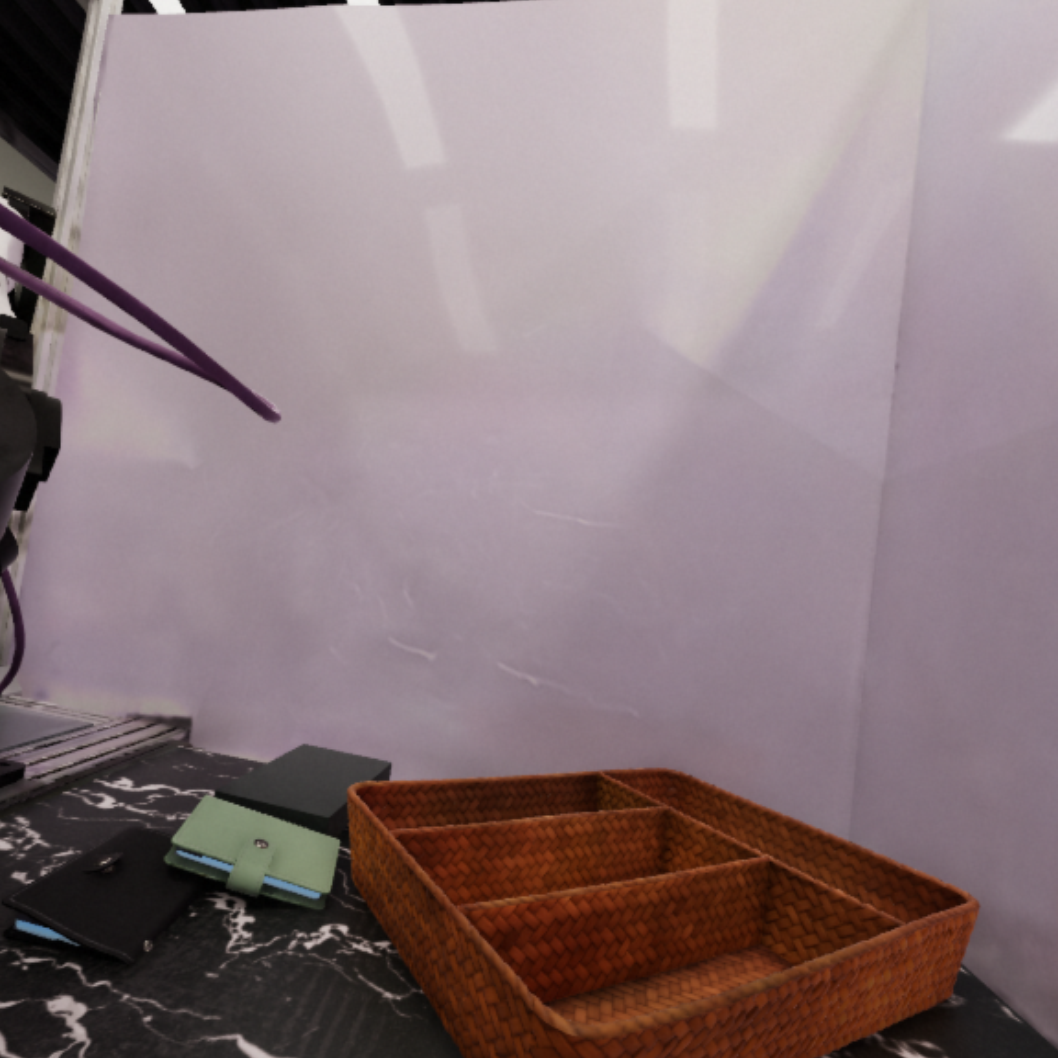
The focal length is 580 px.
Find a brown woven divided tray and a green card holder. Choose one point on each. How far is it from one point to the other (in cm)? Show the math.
Brown woven divided tray: at (640, 897), depth ≈ 33.4 cm
Green card holder: at (263, 856), depth ≈ 37.7 cm
Difference in the image plane ≈ 22.9 cm
Depth difference = 37.7 - 33.4 = 4.3 cm
Total distance = √(difference in the image plane² + depth difference²) = √(22.9² + 4.3²) = 23.3 cm
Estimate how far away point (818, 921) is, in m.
0.361
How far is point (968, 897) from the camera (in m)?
0.373
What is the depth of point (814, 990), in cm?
27.8
